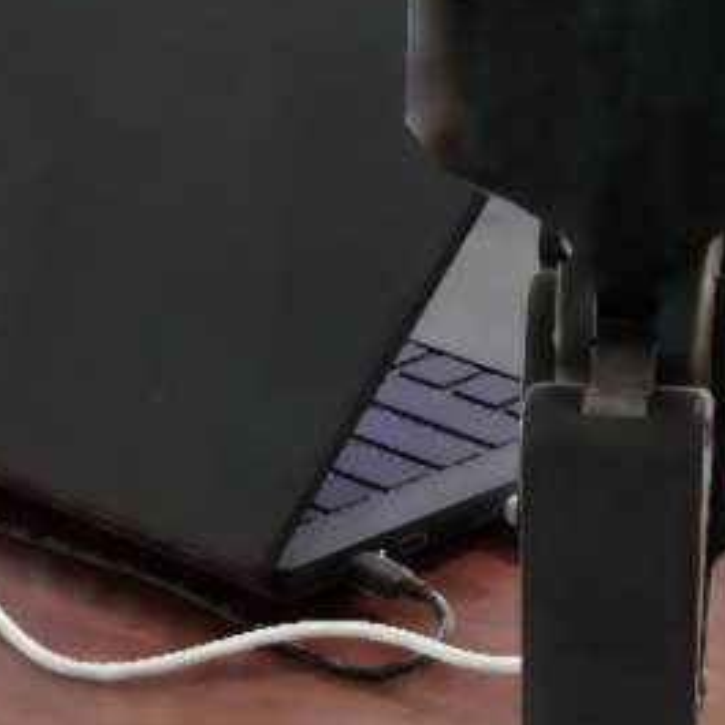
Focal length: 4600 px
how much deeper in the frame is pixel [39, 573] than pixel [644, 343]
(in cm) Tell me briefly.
41.5 cm farther.
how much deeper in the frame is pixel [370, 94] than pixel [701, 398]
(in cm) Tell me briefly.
44.2 cm farther.
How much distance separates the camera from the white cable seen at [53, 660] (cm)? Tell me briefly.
Somewhere near 105.4 cm.
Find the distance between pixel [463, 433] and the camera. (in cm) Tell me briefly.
I'd say 114.2 cm.
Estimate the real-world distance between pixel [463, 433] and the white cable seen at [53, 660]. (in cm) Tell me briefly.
~14.0 cm
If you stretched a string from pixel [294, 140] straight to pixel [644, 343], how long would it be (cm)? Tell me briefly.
approx 43.7 cm
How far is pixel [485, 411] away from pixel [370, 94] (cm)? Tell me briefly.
approx 9.2 cm
